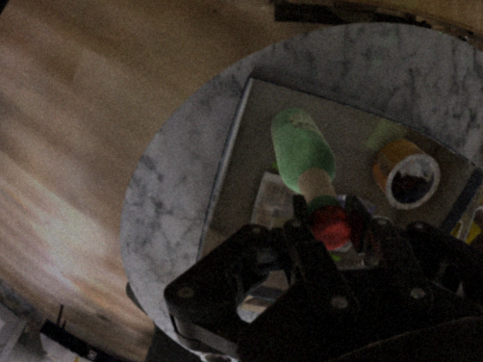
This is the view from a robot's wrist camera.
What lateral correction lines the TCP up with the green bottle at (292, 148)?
Left by 1.7 cm.
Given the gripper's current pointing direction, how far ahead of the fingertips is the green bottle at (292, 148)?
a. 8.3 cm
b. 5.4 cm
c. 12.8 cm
b
